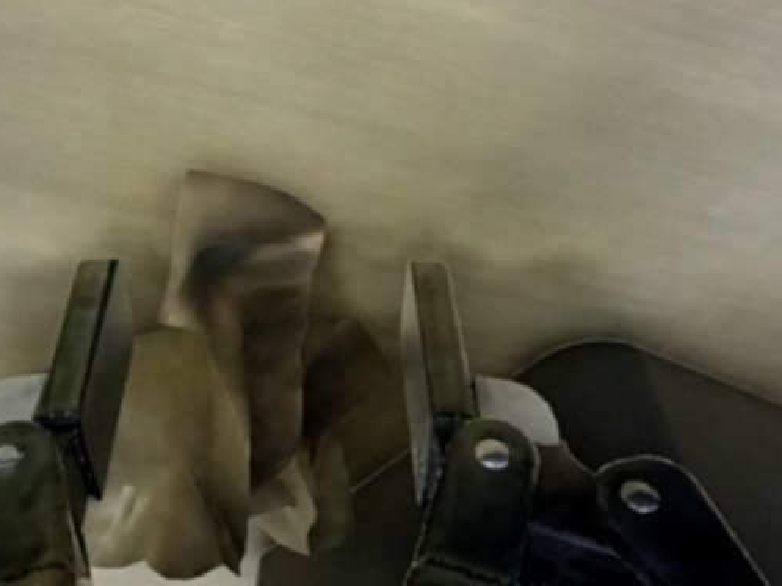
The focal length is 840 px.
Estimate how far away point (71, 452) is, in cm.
12.1
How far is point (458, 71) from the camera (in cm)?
13.1
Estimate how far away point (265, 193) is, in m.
0.148
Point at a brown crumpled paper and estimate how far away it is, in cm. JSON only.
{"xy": [234, 281], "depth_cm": 14.6}
